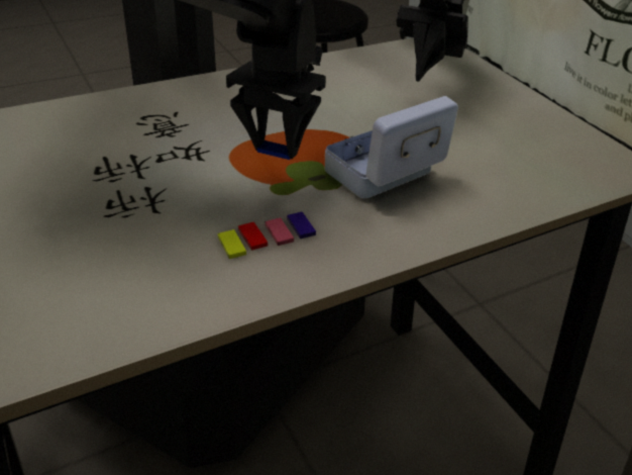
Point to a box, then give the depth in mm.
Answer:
[418,141], 908 mm

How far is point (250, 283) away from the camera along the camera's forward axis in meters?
0.827

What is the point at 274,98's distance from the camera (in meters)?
0.842

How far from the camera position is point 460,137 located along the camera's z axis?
1.095 m

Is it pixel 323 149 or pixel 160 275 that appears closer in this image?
pixel 160 275

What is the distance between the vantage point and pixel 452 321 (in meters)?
1.585

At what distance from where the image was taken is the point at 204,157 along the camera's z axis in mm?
1040

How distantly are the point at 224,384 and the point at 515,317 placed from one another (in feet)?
2.741

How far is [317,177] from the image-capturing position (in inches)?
39.44

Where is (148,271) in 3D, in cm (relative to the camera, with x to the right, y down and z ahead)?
(-18.4, 3.6, 84.3)

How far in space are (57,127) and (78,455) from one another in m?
0.745

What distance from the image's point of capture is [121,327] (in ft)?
2.535

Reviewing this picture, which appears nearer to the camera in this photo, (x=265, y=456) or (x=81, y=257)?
(x=81, y=257)

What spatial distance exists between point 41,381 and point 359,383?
1.051 metres

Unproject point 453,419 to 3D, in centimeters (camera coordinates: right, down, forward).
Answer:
(29.9, 39.2, 160.5)

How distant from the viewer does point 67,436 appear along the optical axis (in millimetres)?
1585

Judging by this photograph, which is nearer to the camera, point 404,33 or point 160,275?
point 160,275

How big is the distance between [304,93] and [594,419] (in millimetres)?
1143
